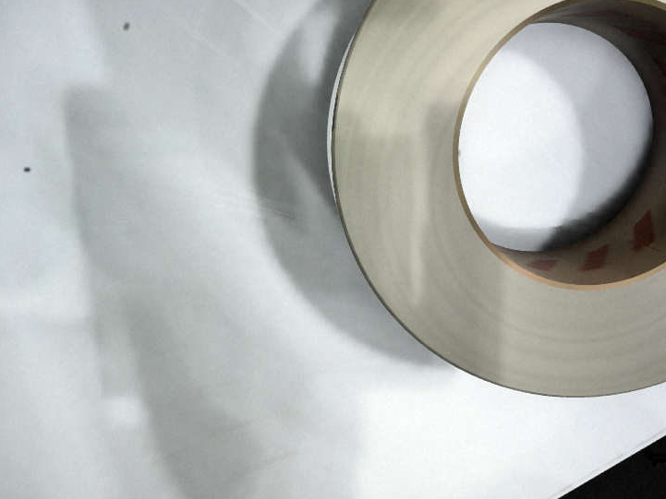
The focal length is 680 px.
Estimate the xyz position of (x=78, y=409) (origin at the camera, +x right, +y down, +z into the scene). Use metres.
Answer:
(-0.094, 0.059, 0.248)

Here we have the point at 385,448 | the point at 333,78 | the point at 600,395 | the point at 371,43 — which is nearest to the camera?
the point at 371,43

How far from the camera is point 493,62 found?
0.228m

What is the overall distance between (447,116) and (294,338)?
10.3 cm

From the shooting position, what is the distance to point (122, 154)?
230mm

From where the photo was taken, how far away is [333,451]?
0.835ft

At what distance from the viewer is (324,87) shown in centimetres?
22.8

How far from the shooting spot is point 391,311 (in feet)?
0.634

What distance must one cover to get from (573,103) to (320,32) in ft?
0.292

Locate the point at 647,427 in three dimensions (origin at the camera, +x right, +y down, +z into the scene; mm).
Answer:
(119, 67, 257)

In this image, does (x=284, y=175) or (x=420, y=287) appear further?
(x=284, y=175)

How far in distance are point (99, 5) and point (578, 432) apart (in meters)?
0.228

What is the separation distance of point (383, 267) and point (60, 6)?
0.137 meters

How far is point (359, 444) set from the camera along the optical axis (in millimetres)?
254

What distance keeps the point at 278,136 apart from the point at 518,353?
106mm

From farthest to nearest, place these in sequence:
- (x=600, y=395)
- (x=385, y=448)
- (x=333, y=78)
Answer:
(x=385, y=448), (x=333, y=78), (x=600, y=395)

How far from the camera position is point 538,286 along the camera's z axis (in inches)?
7.60

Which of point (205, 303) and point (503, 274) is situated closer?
point (503, 274)

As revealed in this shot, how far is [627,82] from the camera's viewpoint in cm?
23.1

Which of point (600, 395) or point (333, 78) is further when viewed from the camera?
point (333, 78)

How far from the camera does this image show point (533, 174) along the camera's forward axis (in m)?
0.236

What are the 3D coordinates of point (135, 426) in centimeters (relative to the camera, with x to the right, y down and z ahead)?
(-7.3, 6.6, 25.0)

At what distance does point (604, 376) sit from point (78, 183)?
181 millimetres
